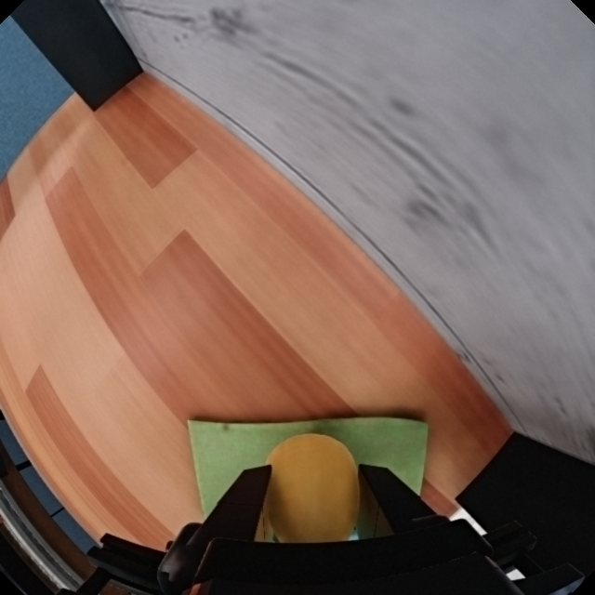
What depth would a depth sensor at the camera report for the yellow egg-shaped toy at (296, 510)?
5.4 cm.

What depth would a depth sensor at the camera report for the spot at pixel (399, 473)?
10.4 cm.

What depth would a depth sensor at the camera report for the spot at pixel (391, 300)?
11.7 cm.

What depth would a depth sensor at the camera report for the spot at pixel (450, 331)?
10.3 cm.

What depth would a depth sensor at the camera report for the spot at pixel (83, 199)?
12.5 cm.

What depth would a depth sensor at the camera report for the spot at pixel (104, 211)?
12.3 cm.

